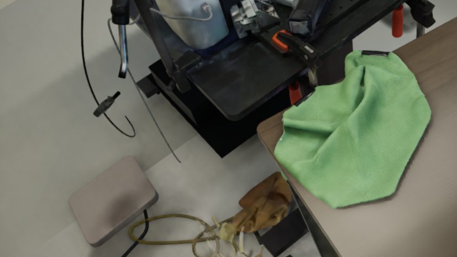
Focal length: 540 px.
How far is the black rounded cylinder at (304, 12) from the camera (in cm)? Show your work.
Real span ≈ 4.7 cm
Edge pixels: (292, 7), (317, 18)
Apparent span = √((317 − 292)² + (18 − 7)²) = 27 px
Depth = focal length × real span / apparent span = 540 × 4.7 / 27 = 94.0 cm
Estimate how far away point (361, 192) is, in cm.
79.5
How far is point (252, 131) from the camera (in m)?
1.64
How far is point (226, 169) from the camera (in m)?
1.70
